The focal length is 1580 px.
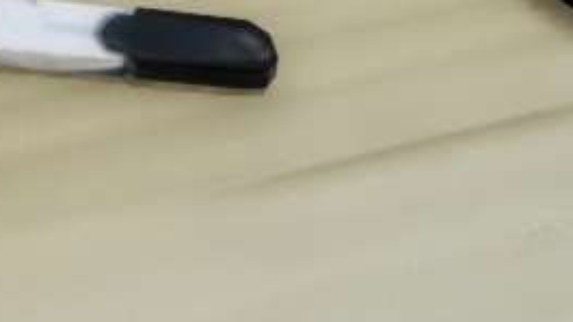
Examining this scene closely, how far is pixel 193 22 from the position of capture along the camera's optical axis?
404 mm

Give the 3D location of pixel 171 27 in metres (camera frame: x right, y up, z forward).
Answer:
(-0.029, 0.034, 0.402)

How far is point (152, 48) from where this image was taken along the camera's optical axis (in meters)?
0.398

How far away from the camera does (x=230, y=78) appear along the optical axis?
40.1 cm

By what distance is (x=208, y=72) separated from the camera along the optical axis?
39.9cm

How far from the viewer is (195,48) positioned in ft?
1.311

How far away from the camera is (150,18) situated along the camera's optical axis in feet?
1.323

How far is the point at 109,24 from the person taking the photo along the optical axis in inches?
15.79

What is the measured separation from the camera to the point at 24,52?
397 mm

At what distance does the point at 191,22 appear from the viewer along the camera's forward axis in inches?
15.89
